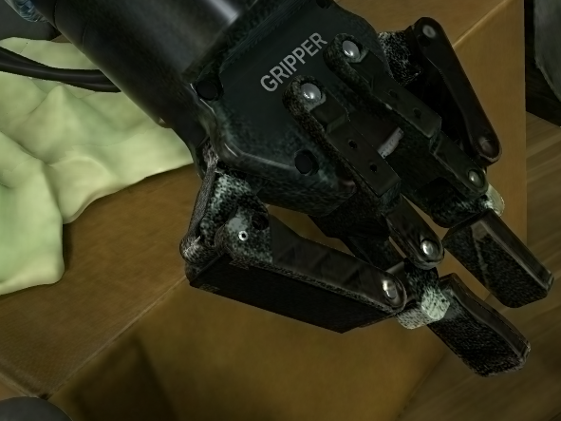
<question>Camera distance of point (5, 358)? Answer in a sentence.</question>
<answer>The z-distance from the camera to point (5, 358) is 12.9 inches.</answer>
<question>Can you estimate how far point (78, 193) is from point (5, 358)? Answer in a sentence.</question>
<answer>The vector from point (5, 358) to point (78, 193) has a length of 4.3 inches.</answer>
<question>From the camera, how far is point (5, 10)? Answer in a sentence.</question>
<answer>The range from the camera to point (5, 10) is 63.3 inches.</answer>
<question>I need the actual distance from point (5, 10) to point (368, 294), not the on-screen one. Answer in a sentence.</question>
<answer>Measured point to point, point (5, 10) and point (368, 294) are 62.8 inches apart.</answer>
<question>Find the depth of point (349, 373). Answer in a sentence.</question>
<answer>Looking through the camera, point (349, 373) is about 19.3 inches away.</answer>
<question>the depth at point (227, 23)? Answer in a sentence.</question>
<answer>The picture puts point (227, 23) at a depth of 7.7 inches.</answer>
